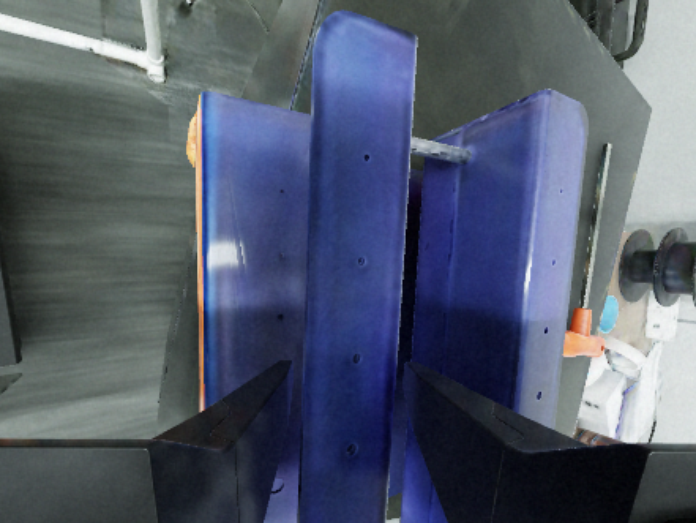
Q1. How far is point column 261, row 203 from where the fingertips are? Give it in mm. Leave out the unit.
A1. 66

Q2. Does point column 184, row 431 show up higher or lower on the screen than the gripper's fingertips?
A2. lower

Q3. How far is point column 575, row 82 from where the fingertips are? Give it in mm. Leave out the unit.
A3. 279

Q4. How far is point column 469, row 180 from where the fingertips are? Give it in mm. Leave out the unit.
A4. 80

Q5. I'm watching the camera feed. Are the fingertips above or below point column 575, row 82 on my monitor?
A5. below

